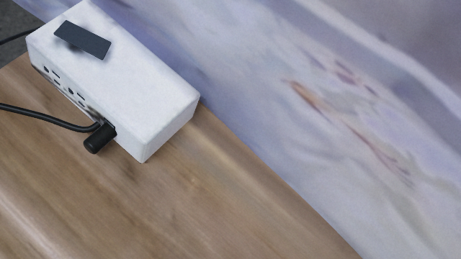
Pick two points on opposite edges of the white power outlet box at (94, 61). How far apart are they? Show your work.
Physical size ≈ 14.4 cm
Opposite edges: (49, 20), (175, 133)
Size in pixels = √((175 − 49)² + (133 − 20)²) = 169 px
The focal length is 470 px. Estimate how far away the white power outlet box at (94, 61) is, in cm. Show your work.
Distance = focal length × physical size ÷ size in pixels = 470 × 14.4 ÷ 169 = 40.0 cm
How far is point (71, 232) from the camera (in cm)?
38.4
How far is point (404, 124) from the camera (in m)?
0.28
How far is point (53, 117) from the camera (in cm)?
41.6
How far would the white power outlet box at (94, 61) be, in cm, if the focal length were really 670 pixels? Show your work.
Distance = focal length × physical size ÷ size in pixels = 670 × 14.4 ÷ 169 = 57.1 cm
